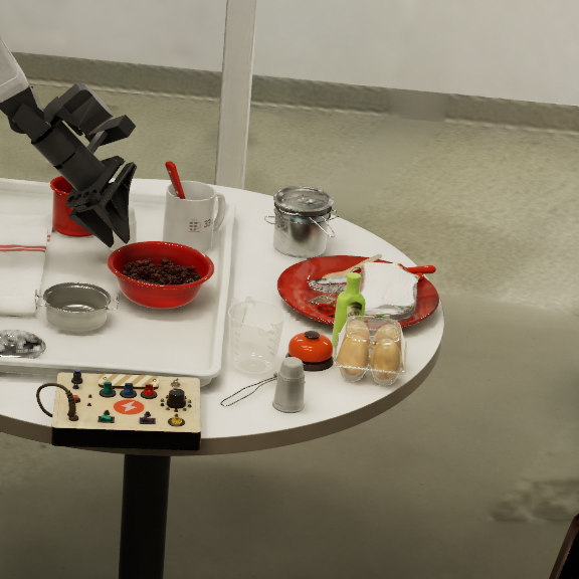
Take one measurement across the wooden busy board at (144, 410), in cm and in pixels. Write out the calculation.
Physical size ≈ 19.5 cm
Edges: (53, 407), (201, 412)
Apparent size = √((201 − 53)² + (412 − 407)²) = 148 px
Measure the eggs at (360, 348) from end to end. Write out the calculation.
Physical size ≈ 10.6 cm
Edges: (334, 346), (406, 353)
Apparent size = √((406 − 334)² + (353 − 346)²) = 72 px
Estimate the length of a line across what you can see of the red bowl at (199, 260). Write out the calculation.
Physical size ≈ 14.9 cm
Edges: (114, 274), (212, 274)
Apparent size = 212 − 114 = 98 px
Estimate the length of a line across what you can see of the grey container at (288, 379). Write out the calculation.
Physical size ≈ 7.8 cm
Edges: (288, 357), (288, 413)
Apparent size = 413 − 357 = 56 px
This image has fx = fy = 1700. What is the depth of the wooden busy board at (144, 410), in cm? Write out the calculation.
Distance = focal length × physical size ÷ apparent size = 1700 × 19.5 ÷ 148 = 224.0 cm
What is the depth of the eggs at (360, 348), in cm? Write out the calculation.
Distance = focal length × physical size ÷ apparent size = 1700 × 10.6 ÷ 72 = 250.3 cm
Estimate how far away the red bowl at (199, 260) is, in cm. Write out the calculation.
Distance = focal length × physical size ÷ apparent size = 1700 × 14.9 ÷ 98 = 258.5 cm
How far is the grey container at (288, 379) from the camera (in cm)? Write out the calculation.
Distance = focal length × physical size ÷ apparent size = 1700 × 7.8 ÷ 56 = 236.8 cm
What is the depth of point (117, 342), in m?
2.490
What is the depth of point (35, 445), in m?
3.601
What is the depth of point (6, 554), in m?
3.241
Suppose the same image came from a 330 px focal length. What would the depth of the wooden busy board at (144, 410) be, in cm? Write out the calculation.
Distance = focal length × physical size ÷ apparent size = 330 × 19.5 ÷ 148 = 43.5 cm
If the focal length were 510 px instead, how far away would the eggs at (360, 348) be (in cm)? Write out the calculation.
Distance = focal length × physical size ÷ apparent size = 510 × 10.6 ÷ 72 = 75.1 cm
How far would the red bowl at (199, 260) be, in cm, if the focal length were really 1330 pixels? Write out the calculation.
Distance = focal length × physical size ÷ apparent size = 1330 × 14.9 ÷ 98 = 202.2 cm
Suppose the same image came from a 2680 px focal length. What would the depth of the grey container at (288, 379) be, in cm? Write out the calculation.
Distance = focal length × physical size ÷ apparent size = 2680 × 7.8 ÷ 56 = 373.3 cm
